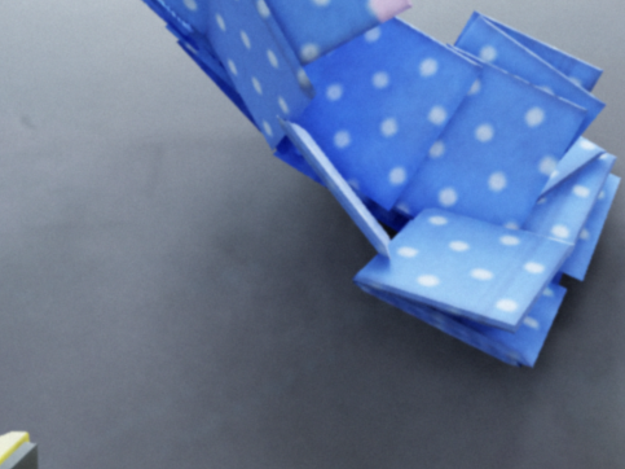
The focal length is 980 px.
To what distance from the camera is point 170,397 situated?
17.42 inches

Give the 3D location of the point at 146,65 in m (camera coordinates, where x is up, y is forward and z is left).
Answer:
(0.110, 0.638, 0.108)

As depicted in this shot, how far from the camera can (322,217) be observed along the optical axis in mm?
529

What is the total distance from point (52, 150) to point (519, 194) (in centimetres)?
27.4

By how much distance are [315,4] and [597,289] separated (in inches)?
7.86

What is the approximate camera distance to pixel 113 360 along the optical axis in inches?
18.05

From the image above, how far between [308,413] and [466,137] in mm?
157

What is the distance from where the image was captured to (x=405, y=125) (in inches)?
19.39

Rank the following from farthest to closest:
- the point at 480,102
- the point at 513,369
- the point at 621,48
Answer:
the point at 621,48 → the point at 480,102 → the point at 513,369

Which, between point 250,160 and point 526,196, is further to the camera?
point 250,160

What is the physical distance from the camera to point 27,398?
0.443 m

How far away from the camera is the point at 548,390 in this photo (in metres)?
0.442

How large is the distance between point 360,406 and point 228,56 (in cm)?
18.7

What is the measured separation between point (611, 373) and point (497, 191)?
0.329ft

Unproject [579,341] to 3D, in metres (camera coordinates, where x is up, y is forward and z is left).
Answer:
(-0.050, 0.462, -0.126)

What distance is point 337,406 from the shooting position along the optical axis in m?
0.437

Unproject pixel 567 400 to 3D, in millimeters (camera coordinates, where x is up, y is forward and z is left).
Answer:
(-74, 437, -114)

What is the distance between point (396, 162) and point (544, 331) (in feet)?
0.372

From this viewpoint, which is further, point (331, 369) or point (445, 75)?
point (445, 75)

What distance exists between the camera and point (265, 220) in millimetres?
527

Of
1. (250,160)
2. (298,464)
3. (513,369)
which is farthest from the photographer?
(250,160)

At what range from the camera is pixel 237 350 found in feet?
1.515

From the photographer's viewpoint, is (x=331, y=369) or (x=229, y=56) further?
(x=229, y=56)
